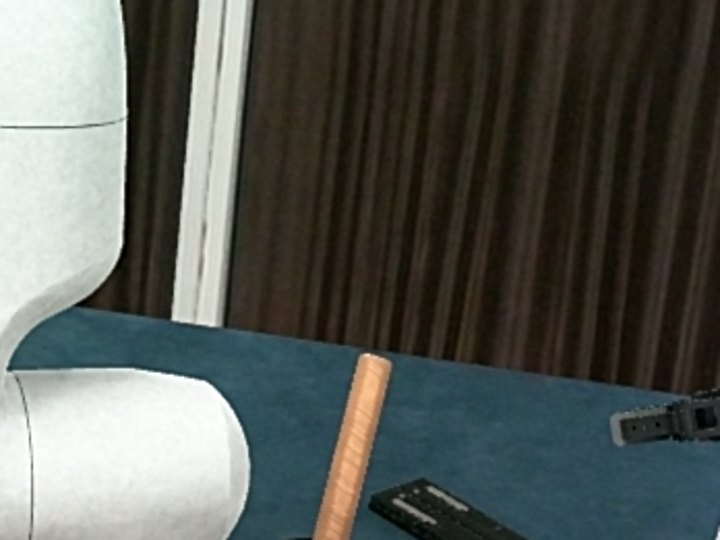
what depth is the wooden rolling pin at (332, 522) at
Give it in metres. Return JSON.
=> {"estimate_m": 1.72}
Quick one: depth of point (541, 1) in metres? Return JSON.
=> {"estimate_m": 2.45}
Note to self: check how much farther point (541, 7) is from the camera than point (114, 203). Give it in metres. Return JSON.
=> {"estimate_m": 1.23}
Nearer to camera: the long black slab at (433, 503), or point (565, 21)? Return JSON.
=> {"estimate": "long black slab at (433, 503)"}
Can you see whether point (547, 150) or point (61, 445) is farther from the camera? Return JSON.
=> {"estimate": "point (547, 150)"}
Find out if point (79, 67) is farther than 0.57 metres from the camera
Return JSON.
=> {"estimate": true}
